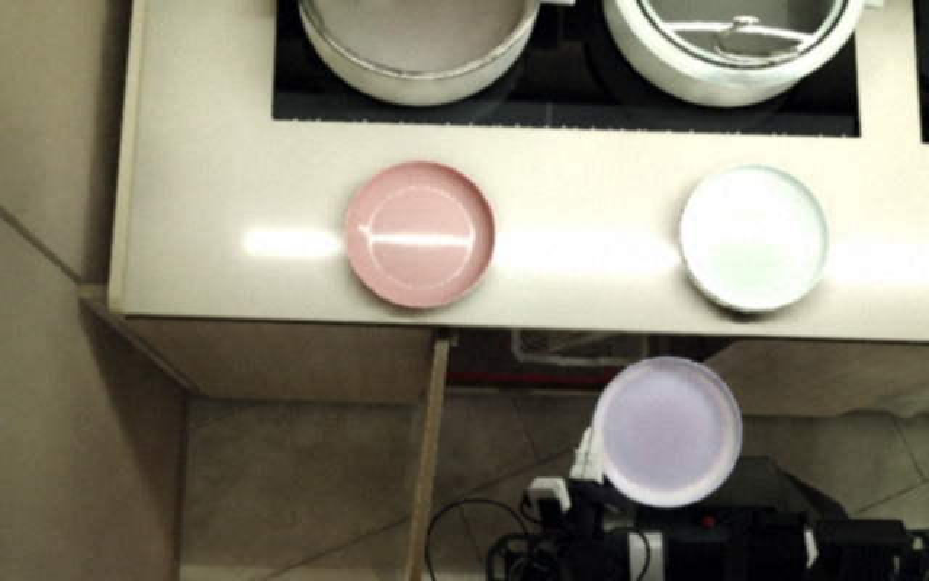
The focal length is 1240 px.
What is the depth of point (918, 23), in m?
1.725
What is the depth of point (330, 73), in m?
1.659
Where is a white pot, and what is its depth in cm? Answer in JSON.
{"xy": [411, 87], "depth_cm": 158.1}
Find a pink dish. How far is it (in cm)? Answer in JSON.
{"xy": [428, 241], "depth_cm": 161.5}
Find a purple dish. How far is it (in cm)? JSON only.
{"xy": [668, 417], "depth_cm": 163.7}
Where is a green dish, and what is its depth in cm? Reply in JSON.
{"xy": [735, 227], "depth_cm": 163.3}
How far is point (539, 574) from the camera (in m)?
1.800
